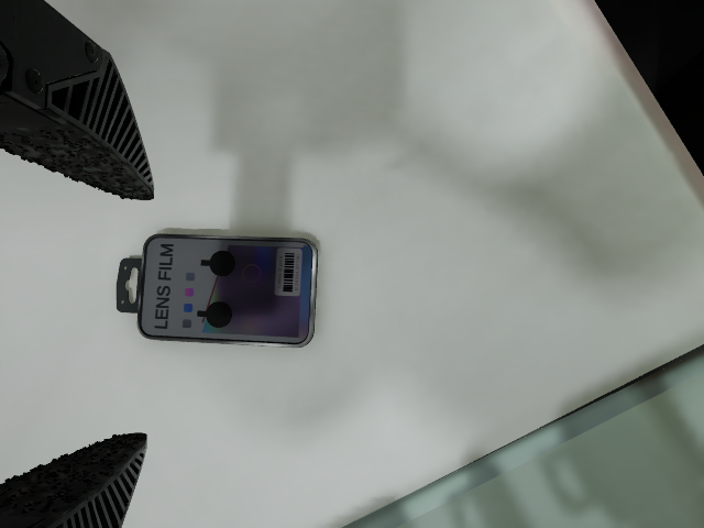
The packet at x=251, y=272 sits 28 cm from the camera.
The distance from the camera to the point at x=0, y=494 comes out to 13 cm.
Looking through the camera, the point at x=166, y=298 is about 28 cm away.
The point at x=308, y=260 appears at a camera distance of 27 cm.
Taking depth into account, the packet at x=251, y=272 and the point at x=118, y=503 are 14 cm apart.
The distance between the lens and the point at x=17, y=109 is 12 cm.
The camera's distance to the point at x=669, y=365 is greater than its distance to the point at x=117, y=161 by 11 cm.
